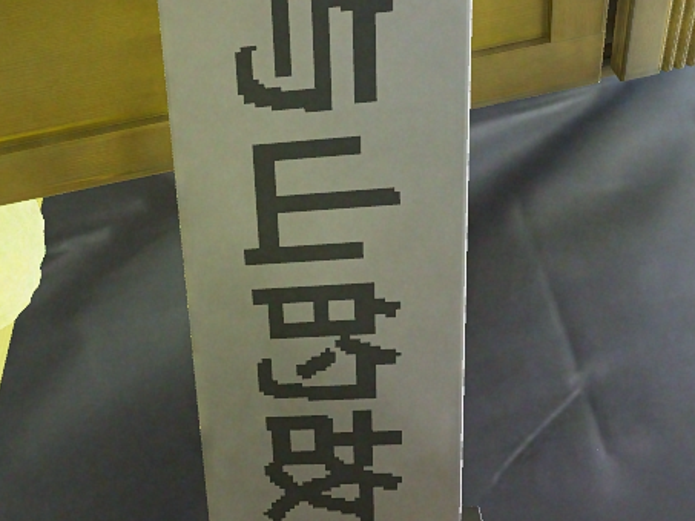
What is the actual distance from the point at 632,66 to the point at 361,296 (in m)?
0.358

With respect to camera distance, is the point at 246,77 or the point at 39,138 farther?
the point at 39,138

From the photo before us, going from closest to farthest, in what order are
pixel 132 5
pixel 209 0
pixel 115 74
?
1. pixel 209 0
2. pixel 132 5
3. pixel 115 74

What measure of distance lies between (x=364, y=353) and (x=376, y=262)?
13 millimetres

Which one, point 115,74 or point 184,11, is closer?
point 184,11

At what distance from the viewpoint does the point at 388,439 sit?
0.104 metres

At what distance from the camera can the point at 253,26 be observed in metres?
0.090

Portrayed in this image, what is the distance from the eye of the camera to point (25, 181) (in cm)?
41.3

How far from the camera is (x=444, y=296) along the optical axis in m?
0.097

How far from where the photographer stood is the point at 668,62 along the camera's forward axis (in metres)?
0.399

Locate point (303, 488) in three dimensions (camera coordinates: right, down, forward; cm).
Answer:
(-0.7, 3.4, 10.9)

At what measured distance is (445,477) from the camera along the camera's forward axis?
0.105 meters

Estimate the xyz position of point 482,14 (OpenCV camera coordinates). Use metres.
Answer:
(0.071, -0.130, 0.376)

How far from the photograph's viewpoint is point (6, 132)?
395 mm

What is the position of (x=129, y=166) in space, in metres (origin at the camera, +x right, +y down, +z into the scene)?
(-0.123, -0.053, 0.413)

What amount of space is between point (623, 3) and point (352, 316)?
346 millimetres

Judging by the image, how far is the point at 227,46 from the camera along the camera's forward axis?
0.091 meters

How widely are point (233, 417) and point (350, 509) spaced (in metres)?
0.022

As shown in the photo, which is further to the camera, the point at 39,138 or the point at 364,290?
the point at 39,138

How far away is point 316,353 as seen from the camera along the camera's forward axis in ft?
0.335

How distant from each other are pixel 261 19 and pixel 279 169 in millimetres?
19

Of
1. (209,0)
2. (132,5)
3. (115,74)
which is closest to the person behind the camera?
(209,0)
